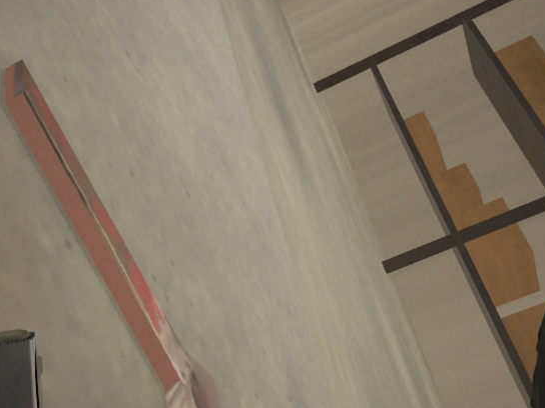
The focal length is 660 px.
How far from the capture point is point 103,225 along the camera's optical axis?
37.8 centimetres

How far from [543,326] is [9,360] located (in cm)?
6.1

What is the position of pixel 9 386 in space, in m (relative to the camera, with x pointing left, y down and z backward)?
(0.026, 0.018, -0.065)

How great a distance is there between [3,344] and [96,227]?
31.3 centimetres

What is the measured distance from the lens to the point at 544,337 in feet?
0.265

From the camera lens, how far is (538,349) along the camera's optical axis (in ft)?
0.272

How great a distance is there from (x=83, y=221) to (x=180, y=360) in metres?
0.105

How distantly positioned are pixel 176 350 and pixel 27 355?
340mm

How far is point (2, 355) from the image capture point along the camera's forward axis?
0.206 ft

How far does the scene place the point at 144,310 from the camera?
0.382 metres

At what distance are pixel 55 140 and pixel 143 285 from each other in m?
0.099

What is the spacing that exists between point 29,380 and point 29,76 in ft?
1.082

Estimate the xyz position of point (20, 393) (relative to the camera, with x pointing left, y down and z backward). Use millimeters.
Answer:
(27, 20, -68)

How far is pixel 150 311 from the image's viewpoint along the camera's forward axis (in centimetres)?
38.9

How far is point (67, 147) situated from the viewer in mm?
376

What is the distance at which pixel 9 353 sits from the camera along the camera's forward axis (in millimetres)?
65

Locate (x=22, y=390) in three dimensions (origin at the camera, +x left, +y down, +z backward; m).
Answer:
(0.027, 0.020, -0.069)

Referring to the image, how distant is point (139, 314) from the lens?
0.379 metres
